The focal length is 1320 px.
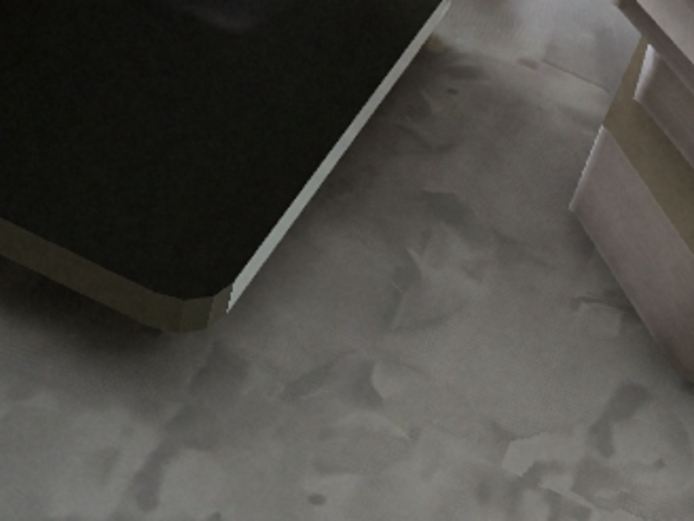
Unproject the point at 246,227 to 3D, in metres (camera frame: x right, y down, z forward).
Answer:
(-0.021, -0.007, 0.281)

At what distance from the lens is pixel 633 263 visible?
0.325m

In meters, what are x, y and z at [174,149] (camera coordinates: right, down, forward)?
(-0.036, -0.024, 0.292)

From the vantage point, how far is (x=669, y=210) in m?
0.308

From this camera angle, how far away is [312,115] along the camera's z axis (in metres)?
0.309

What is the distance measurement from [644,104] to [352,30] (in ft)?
0.250

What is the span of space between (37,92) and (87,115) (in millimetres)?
12

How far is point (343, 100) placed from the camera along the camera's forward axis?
0.316m

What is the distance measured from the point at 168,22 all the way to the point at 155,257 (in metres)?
0.075

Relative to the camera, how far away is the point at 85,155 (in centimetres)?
28.4

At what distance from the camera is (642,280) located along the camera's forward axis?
0.323 m

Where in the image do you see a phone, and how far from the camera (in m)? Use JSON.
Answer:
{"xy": [206, 132], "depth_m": 0.298}

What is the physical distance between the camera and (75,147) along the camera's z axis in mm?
285

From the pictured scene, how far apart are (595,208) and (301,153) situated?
84mm

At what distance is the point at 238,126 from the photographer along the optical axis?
0.988 feet
